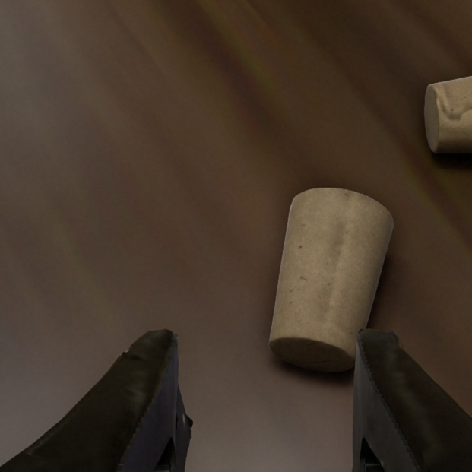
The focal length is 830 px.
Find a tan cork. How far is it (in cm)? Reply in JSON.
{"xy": [318, 242], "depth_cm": 15.5}
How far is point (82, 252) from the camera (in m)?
0.173
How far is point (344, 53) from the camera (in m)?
0.206
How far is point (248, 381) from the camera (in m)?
0.160
